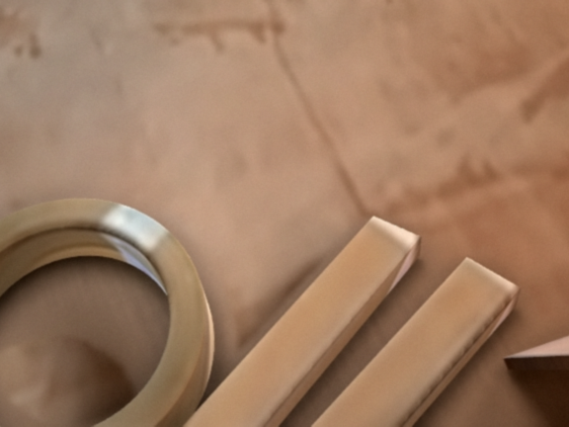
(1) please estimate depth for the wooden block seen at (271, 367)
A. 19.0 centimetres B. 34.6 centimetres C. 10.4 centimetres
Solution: B
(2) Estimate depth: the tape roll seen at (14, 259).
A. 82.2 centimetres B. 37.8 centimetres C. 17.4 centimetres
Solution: B
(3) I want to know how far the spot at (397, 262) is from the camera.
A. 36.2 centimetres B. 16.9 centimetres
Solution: A
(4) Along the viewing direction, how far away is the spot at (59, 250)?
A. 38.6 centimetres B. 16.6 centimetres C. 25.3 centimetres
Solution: A
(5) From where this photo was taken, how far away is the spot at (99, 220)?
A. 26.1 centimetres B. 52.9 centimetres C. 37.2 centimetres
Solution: C
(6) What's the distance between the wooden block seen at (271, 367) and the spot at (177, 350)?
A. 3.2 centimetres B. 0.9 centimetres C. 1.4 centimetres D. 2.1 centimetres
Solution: A
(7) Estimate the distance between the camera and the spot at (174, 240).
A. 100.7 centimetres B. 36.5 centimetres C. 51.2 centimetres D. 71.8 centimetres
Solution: B
